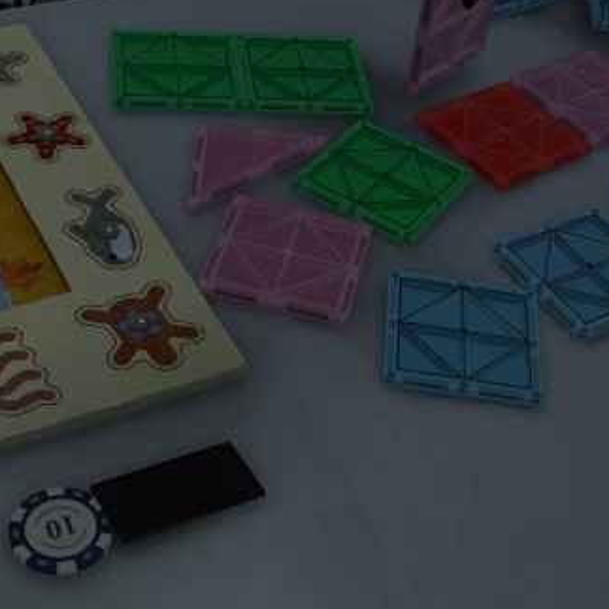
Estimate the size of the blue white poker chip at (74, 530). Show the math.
Physical size ≈ 4.0 cm
Edge pixels: (9, 530), (112, 530)
Size in the image = 112 − 9 = 103 px
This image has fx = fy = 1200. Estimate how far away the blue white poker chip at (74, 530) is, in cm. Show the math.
Depth = focal length × physical size / size in the image = 1200 × 4.0 / 103 = 46.6 cm
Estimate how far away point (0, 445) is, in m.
0.49
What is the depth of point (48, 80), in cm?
67.3
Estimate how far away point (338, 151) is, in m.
0.66
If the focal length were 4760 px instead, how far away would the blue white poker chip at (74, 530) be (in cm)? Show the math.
Depth = focal length × physical size / size in the image = 4760 × 4.0 / 103 = 184.9 cm
